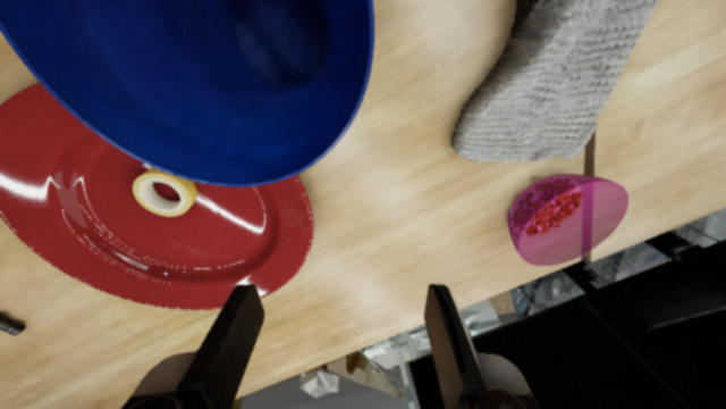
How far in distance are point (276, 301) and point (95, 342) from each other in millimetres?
261

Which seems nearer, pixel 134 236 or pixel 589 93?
pixel 589 93

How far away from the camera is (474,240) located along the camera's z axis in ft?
1.093

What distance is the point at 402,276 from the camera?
0.356 m

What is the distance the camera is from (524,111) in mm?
228

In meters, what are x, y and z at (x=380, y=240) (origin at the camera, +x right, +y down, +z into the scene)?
(0.022, 0.045, 0.311)

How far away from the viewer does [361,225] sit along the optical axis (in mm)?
294

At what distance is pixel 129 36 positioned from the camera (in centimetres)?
8.8

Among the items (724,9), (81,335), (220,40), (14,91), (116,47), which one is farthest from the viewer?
(81,335)

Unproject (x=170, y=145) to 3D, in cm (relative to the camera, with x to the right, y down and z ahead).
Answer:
(-6.8, -2.1, 8.8)

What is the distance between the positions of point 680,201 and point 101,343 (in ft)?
2.738

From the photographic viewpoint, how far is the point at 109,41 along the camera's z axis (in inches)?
3.15

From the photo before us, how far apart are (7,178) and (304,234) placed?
0.234 m

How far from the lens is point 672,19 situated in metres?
0.213

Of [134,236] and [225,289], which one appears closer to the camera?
[134,236]

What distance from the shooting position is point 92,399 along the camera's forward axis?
1.418ft

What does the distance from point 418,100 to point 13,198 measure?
34.9 cm
